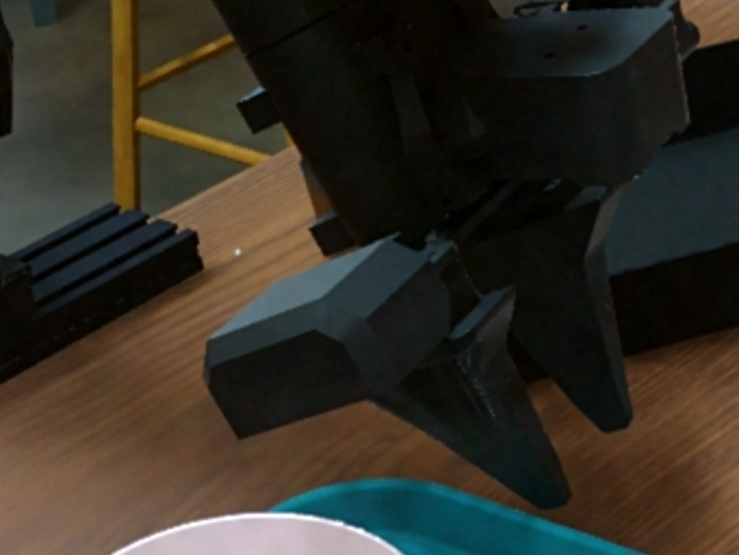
the surface at 605,131 camera depth	49.4 cm
the surface at 68,233 minus the surface at 419,53 depth	37.1 cm
camera depth of the surface at 308,384	48.8 cm
range to the surface at 228,16	53.6 cm
sensor-to-surface at 399,527 distance	67.7 cm
camera range to the surface at 737,360	76.6 cm
